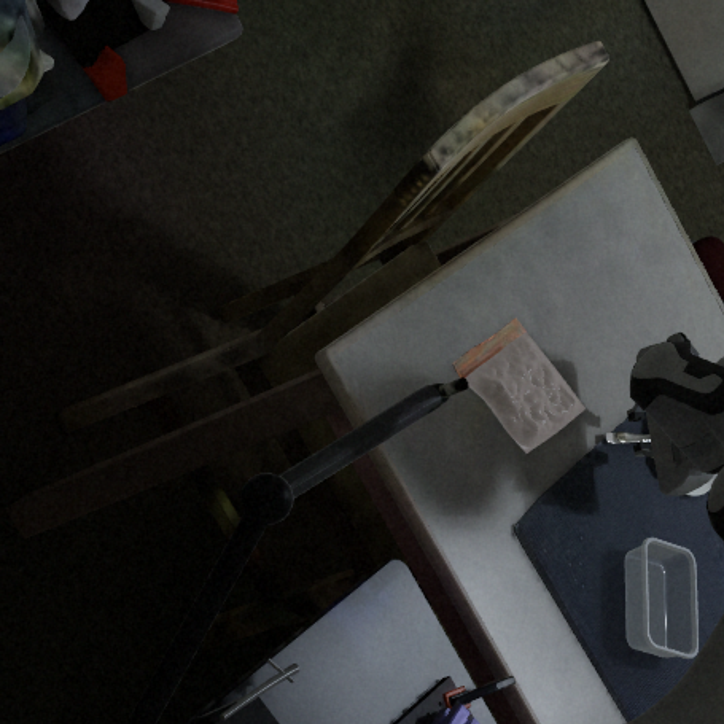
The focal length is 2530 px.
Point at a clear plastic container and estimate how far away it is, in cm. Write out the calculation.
Pixel: (648, 581)
Endpoints: (661, 541), (661, 657)
Size in pixels = 657 - 541 = 116 px
Physical size ≈ 15.4 cm
Depth = focal length * physical size / size in pixels = 2530 * 15.4 / 116 = 335.9 cm
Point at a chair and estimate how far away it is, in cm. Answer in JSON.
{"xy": [447, 174], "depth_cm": 343.4}
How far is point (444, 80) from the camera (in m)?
4.499
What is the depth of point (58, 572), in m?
3.650
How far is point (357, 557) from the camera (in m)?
3.527
